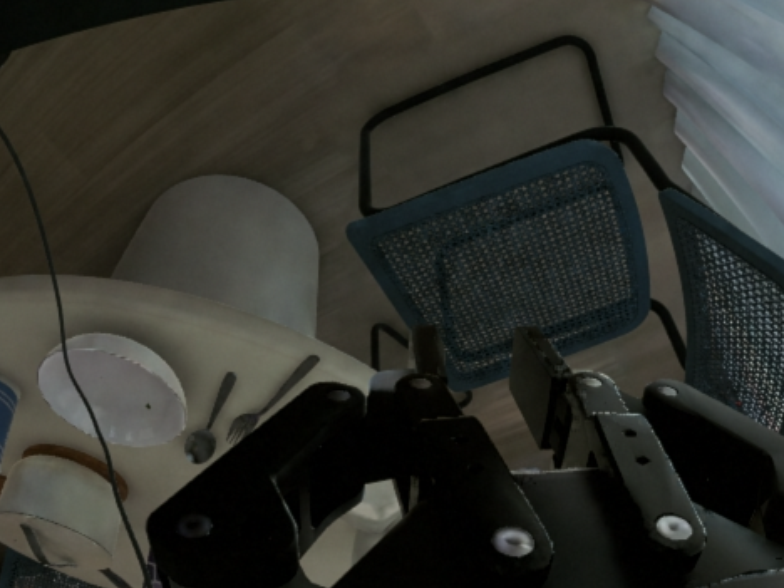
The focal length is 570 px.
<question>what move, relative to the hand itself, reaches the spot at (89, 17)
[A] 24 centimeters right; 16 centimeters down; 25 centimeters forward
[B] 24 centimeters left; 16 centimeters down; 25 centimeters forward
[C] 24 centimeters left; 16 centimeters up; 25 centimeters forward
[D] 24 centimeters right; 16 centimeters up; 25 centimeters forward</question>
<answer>C</answer>
